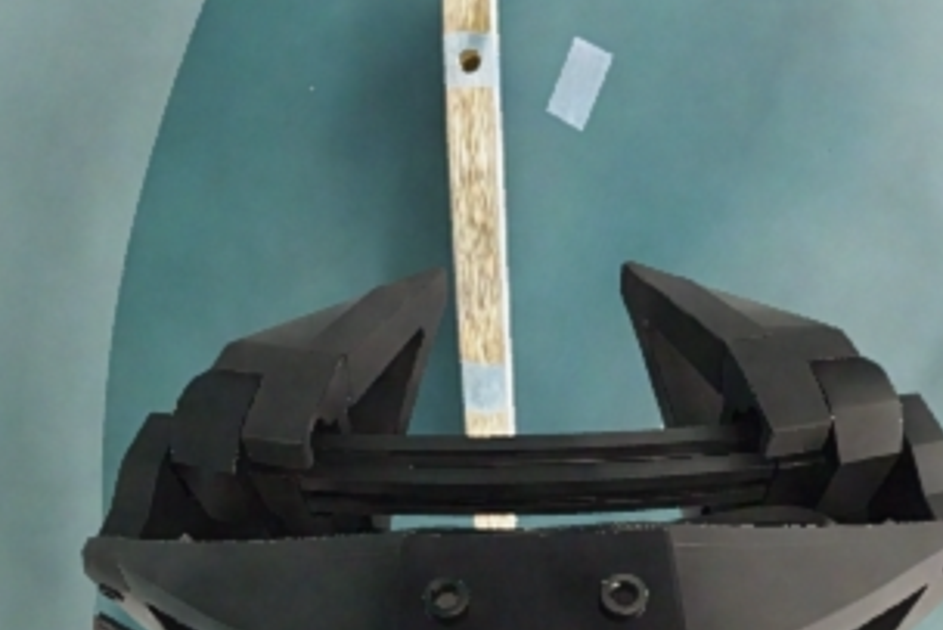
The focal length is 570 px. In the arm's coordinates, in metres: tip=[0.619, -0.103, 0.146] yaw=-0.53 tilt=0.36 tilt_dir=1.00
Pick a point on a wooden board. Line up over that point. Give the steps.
Wooden board: at (476, 94)
Where the gripper would land: (528, 240)
Error right in the image ≈ -0.017 m
Error up in the image ≈ 0.056 m
Image right, in the arm's axes = (cos(yaw), sin(yaw)) = (cos(-0.53), sin(-0.53)) = (0.863, -0.506)
Image up, in the arm's axes = (-sin(yaw), cos(yaw)) = (0.506, 0.863)
Move = error right * image right + error up * image up = -0.017 * (0.863, -0.506) + 0.056 * (0.506, 0.863) = (0.014, 0.057) m
Target = tip + move = (0.619, -0.103) + (0.014, 0.057) = (0.633, -0.046) m
Length of the move = sqrt(0.014^2 + 0.057^2) = 0.059 m
Lined up to begin with (within 0.02 m)? 0.059 >= 0.02, so no
